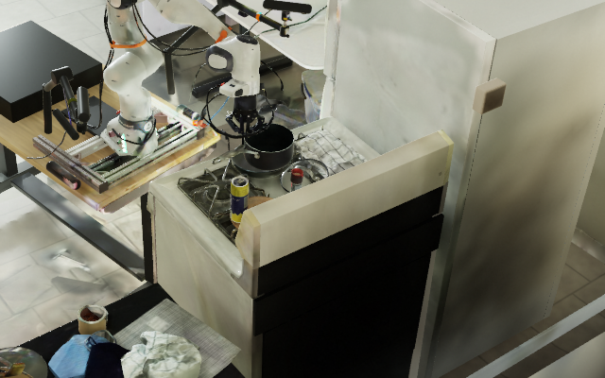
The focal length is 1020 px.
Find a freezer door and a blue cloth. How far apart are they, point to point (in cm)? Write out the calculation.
Freezer door: pixel (334, 39), depth ≈ 360.0 cm
Blue cloth: pixel (68, 352), depth ≈ 293.8 cm
Gap across the image ≈ 127.8 cm
Depth gap = 360.0 − 293.8 = 66.2 cm
Distance = √(gap across the image² + depth gap²) = √(127.8² + 66.2²) = 143.9 cm
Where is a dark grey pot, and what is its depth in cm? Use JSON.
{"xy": [263, 151], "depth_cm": 325.4}
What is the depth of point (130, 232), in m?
4.548
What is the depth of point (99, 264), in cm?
437.5
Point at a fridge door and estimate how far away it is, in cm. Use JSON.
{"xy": [329, 93], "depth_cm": 374.9}
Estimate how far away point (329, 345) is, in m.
3.349
